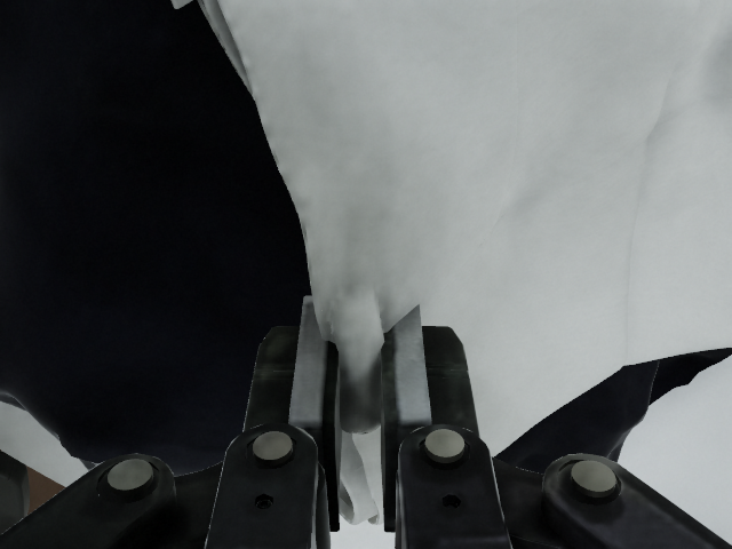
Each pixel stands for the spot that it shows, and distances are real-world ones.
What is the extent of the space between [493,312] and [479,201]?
0.049 metres

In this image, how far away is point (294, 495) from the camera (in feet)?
0.353

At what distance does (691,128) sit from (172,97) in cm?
11.9

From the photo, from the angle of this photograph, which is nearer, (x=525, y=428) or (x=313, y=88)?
(x=313, y=88)

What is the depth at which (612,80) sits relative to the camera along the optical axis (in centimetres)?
15.6

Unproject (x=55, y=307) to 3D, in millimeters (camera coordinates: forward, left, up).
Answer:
(252, 90, -9)

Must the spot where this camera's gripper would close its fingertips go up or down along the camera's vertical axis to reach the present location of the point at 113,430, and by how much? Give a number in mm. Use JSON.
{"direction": "down", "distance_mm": 39}

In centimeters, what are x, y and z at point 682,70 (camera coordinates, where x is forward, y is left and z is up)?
(17.3, -6.3, 4.1)

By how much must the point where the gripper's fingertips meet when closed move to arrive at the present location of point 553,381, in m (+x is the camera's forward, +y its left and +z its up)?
(0.058, -0.047, -0.015)

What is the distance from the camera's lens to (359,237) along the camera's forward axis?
13.2 cm

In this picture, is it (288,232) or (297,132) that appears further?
(288,232)

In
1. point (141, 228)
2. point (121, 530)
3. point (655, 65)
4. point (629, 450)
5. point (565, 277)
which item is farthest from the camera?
point (629, 450)

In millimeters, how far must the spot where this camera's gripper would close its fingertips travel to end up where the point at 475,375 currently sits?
48

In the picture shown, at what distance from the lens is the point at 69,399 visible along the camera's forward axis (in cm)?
27.3

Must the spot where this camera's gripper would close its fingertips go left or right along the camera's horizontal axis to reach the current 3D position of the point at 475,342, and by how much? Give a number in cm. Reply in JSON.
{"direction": "right", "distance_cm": 2.5}

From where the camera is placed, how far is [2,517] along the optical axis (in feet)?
2.204

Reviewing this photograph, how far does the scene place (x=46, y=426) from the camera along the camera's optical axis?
11.46 inches

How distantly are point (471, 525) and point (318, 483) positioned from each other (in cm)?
2.3

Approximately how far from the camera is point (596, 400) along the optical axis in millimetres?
287

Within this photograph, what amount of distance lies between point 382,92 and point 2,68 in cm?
14.0

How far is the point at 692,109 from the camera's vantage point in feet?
0.620

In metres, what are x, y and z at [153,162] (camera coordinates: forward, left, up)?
(0.224, 0.055, 0.029)

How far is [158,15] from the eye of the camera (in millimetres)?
185

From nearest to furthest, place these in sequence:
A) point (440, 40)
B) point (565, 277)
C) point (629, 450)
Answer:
point (440, 40) → point (565, 277) → point (629, 450)

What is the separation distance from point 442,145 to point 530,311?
0.254 feet

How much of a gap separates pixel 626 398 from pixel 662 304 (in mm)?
74

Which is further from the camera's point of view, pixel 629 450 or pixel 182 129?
pixel 629 450
